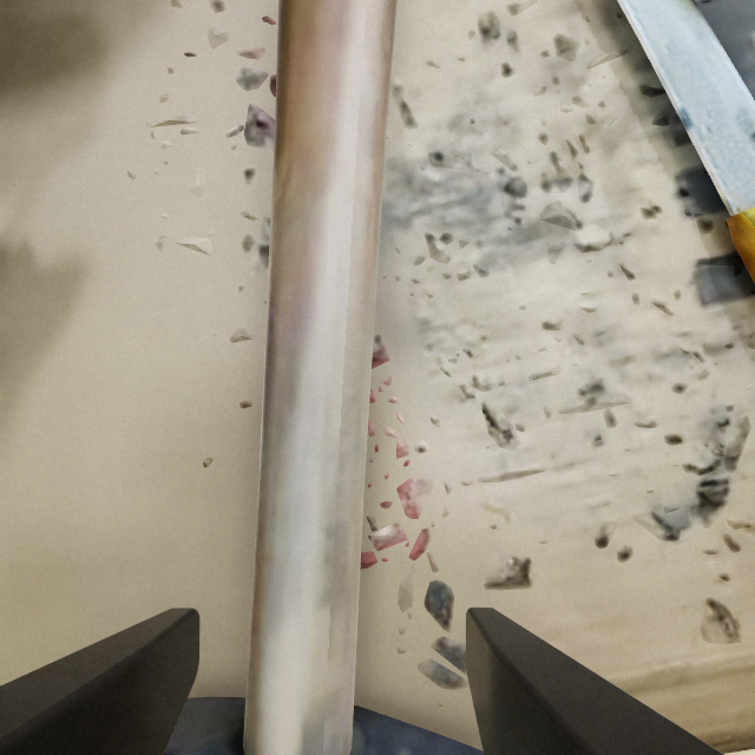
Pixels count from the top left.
how far is the surface at (184, 66) off the gripper line vertically in the hand cam
(Unit: cm) No need to be exact.
The surface at (184, 66) is 14 cm up.
The large cardboard mat at (632, 625) within 20 cm of the fingers' ends?
Yes.
how far left or right do the fingers have to go to be in line with the surface at (152, 234)
(Unit: cm) No need to be exact.
It comes to 6 cm to the left.
What is the fingertip distance to the surface at (726, 724) in cm? No need to be exact.
13 cm from the fingertips.
